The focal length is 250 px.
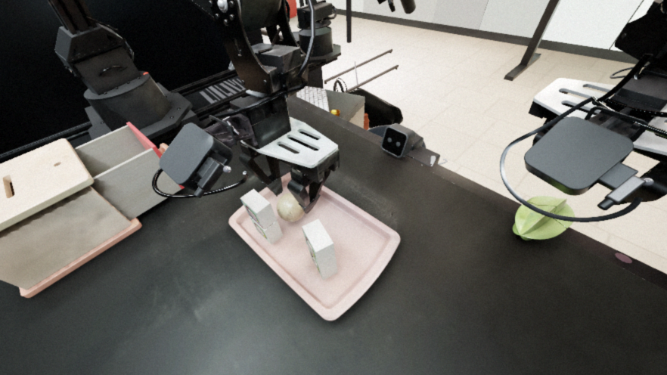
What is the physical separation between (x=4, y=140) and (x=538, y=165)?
0.964 meters

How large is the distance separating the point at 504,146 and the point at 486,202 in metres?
1.556

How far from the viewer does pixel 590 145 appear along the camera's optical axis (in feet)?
0.634

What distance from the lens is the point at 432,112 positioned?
6.471 ft

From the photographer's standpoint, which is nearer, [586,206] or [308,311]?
[308,311]

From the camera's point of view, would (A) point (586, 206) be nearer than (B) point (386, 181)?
No

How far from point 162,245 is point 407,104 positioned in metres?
2.062

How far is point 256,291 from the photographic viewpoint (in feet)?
0.988

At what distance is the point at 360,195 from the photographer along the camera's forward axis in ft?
1.319

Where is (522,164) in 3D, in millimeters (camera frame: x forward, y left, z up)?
(1522, -1112, 135)

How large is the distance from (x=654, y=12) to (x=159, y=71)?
0.897m

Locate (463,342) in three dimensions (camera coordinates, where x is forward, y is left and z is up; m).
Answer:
(0.257, -0.132, -0.159)

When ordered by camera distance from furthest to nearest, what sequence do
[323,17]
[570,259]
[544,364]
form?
[323,17], [570,259], [544,364]

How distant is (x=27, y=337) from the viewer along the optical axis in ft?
0.898

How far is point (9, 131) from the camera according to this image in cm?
52.8

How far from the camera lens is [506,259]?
317 millimetres

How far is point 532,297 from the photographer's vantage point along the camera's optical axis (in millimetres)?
285

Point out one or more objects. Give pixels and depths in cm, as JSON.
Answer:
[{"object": "small block", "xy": [262, 212], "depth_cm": 29.5}, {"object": "wooden box", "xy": [82, 202], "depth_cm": 30.9}]
